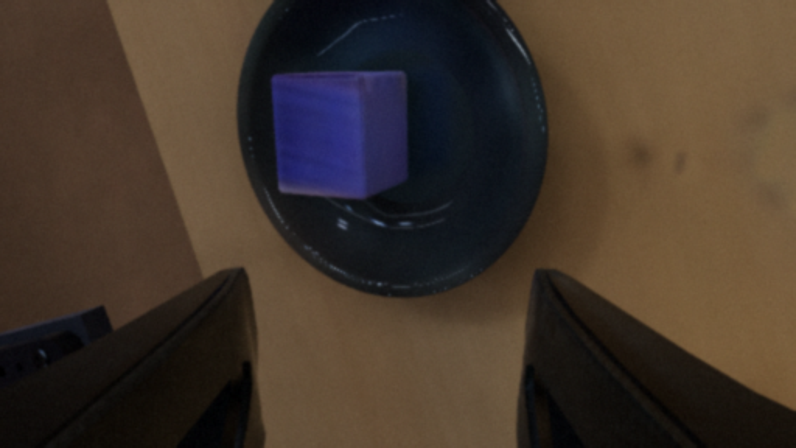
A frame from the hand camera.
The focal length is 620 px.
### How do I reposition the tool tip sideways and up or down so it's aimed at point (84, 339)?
13.6 cm left; 13.4 cm down

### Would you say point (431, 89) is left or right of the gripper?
right

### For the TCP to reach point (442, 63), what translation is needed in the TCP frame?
1.4 cm right; 0.0 cm up; 10.6 cm forward

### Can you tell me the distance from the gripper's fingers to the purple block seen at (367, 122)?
8.5 cm

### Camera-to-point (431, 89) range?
17.4 cm

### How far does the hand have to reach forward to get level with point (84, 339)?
14.3 cm

